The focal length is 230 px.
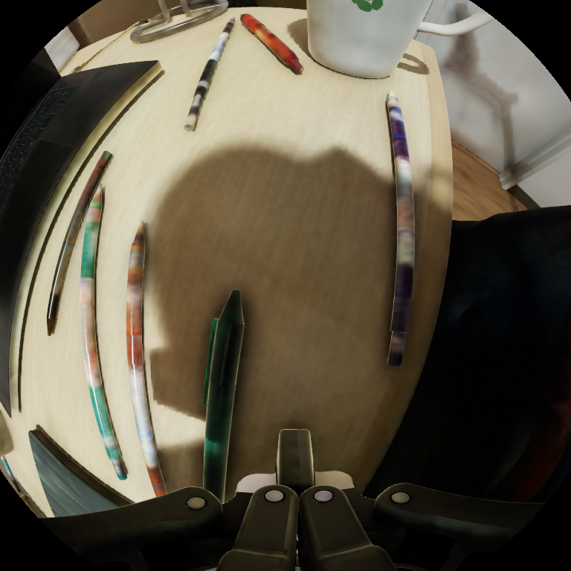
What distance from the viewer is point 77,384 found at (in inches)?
3.87

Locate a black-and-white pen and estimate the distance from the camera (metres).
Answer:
[218, 50], 0.115 metres

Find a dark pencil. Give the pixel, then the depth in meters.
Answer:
[68,240], 0.101 meters

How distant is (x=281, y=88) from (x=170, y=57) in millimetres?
133

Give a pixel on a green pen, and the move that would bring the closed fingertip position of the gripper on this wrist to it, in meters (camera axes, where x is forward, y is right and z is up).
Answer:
(230,322), offset (0.008, -0.025, 0.055)

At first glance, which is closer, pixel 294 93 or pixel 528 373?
pixel 528 373

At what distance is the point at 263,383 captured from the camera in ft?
0.328

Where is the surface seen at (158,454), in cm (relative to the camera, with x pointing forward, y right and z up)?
(9.5, -7.2, -9.7)

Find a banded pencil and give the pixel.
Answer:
(136, 295)

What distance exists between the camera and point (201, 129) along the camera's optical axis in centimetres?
11.3

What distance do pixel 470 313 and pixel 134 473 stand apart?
0.736ft

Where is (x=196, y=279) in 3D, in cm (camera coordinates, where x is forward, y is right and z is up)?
(10.4, -4.2, 0.3)

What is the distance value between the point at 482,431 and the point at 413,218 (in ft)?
0.331

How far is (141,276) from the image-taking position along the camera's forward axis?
0.100 metres

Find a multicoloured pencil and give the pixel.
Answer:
[398,323]

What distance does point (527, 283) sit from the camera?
0.235 ft

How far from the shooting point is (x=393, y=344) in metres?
0.096

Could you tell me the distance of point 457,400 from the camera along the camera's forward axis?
77 millimetres

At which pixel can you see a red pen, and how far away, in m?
(279, 51), 0.111 m

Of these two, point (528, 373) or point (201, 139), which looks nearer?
point (528, 373)

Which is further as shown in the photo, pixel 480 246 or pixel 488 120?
pixel 488 120

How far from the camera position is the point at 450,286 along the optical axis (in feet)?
0.415

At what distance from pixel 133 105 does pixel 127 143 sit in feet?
0.149
